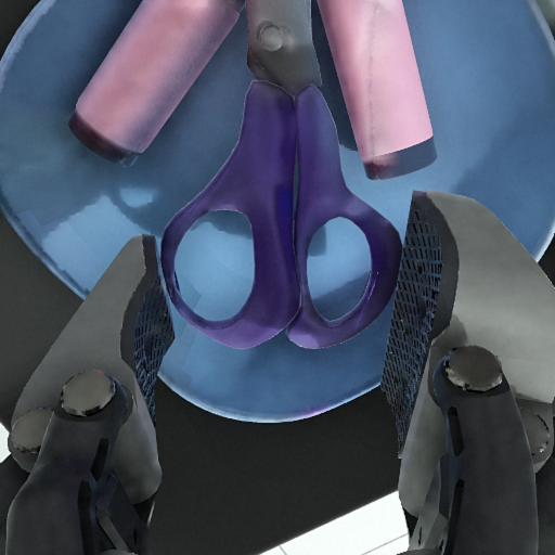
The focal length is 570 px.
> Which of the spot at (492, 457) and the purple scissors near (322, 190) is at the front, depth-wise?
spot at (492, 457)
> Next, the distance between the pink thread spool near (390, 66) and the purple scissors near (322, 190). Use centimeters. Just the number.
3.2
> Depth order question: does the spot at (274, 343) come after the pink thread spool near (390, 66) going away from the camera?
Yep
> Could you work out the distance between the spot at (466, 350) and the spot at (137, 348)? Use centimeters. Just the number.
5.8
> Checking: how far is the spot at (435, 57) from my camera right now? Use centimeters. Just the number.
14.3
